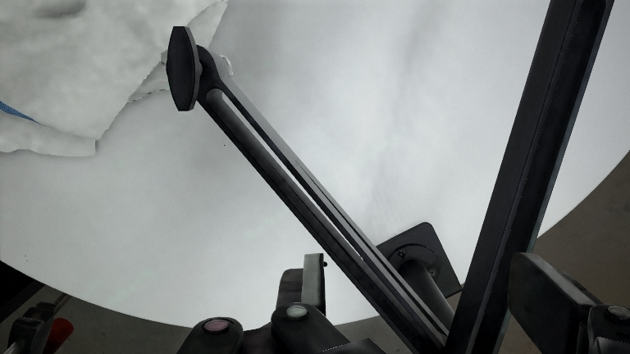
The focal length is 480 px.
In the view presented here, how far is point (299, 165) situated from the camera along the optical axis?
0.916 feet

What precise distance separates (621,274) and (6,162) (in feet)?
4.568

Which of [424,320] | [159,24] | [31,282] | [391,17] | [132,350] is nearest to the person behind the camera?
[424,320]

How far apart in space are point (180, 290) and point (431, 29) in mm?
357

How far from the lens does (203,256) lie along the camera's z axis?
1.603ft

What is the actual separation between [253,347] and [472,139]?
0.405 m

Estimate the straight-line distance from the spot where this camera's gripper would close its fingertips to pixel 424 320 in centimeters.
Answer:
12.4

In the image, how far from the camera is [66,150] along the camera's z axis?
455 mm

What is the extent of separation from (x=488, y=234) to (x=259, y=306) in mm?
310

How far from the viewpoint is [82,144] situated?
1.494 ft

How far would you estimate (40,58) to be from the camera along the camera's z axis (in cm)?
40.1

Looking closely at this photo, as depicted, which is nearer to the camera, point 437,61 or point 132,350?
point 437,61

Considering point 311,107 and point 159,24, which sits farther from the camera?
point 311,107

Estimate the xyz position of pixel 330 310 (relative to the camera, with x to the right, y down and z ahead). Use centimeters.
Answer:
(1.7, 13.9, 50.5)

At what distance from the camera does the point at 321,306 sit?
4.87 inches

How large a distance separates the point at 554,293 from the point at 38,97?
1.404ft

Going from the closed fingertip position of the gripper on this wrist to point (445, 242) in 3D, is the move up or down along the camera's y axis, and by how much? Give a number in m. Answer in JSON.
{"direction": "down", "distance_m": 0.034}

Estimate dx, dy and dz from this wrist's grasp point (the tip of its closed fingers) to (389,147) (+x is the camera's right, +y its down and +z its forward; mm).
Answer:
(38, -62, 304)

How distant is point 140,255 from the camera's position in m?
0.486

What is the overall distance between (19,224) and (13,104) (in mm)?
128

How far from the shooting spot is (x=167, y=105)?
1.501 ft

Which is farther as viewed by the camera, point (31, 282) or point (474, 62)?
point (31, 282)

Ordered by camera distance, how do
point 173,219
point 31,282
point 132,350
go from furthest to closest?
point 132,350 > point 31,282 > point 173,219

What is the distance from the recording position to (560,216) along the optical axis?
0.491 metres

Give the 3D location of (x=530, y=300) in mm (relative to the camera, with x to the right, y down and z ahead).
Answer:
(65, 37, 147)

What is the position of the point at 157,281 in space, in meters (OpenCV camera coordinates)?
(-0.160, 0.107, 0.493)

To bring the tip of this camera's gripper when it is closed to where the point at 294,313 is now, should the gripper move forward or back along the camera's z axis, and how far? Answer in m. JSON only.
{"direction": "back", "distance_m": 0.054}
